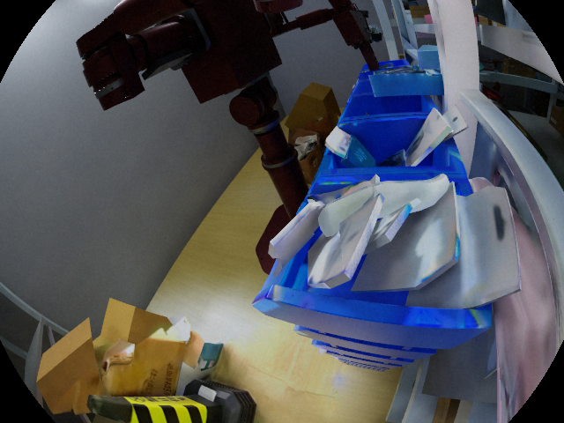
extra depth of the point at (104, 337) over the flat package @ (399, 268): 19.6 inches.
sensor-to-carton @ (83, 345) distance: 14.4 inches.
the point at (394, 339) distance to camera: 4.7 inches.
